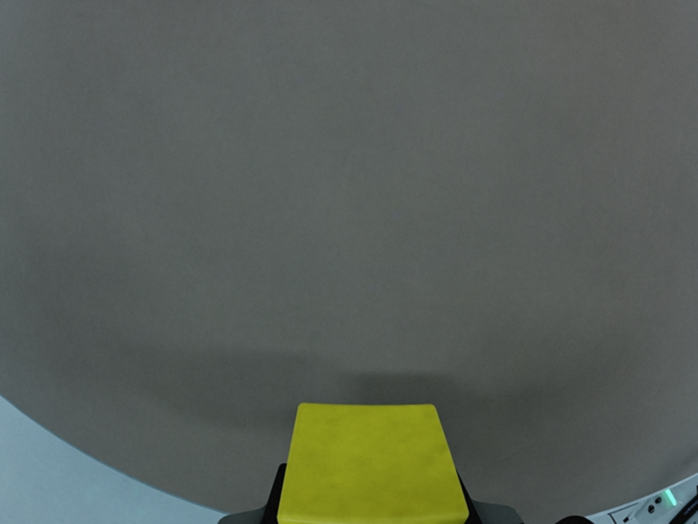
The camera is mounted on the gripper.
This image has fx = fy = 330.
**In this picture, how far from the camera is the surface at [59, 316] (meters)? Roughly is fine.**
It's 0.16 m away.

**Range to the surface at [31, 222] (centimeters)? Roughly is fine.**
Looks like 14 cm.

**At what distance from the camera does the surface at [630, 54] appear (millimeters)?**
108 mm from the camera.

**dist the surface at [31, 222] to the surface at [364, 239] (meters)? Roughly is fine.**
Just about 0.21 m.

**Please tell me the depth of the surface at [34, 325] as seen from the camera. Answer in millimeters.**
161 mm or so.

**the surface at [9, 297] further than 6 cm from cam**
yes

